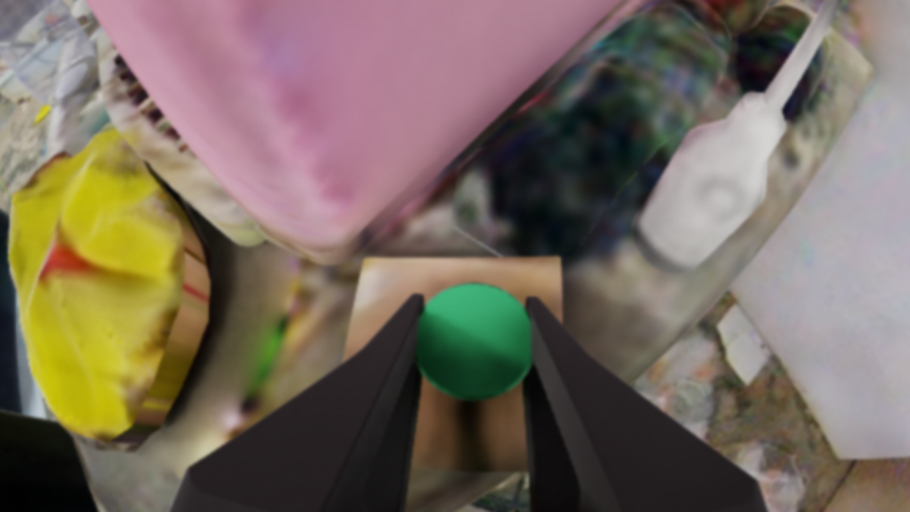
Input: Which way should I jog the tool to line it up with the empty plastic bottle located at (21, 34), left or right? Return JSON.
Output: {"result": "left"}
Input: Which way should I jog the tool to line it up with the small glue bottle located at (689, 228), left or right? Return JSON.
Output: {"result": "right"}
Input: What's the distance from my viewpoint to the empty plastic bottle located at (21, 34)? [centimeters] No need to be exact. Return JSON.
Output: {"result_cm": 15}
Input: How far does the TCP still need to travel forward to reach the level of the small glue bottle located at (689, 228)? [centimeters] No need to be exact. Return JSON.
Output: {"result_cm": 2}
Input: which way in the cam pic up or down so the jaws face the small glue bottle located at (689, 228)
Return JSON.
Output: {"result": "up"}
